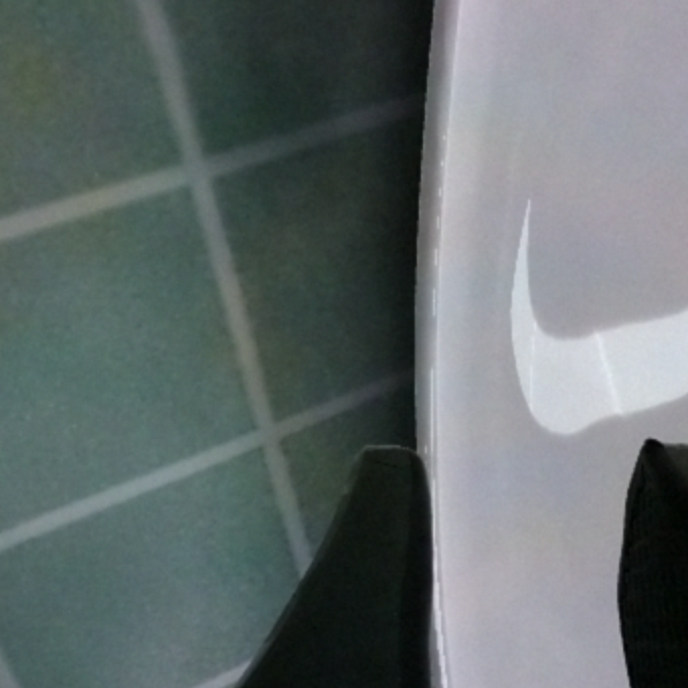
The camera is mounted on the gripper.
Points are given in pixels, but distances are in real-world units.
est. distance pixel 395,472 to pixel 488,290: 5.9 cm.
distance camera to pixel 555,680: 16.2 cm.
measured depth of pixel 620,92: 13.1 cm.
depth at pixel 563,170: 13.1 cm.
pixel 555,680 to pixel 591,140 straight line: 9.6 cm.
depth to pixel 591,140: 13.1 cm.
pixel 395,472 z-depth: 7.7 cm.
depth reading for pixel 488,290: 13.1 cm.
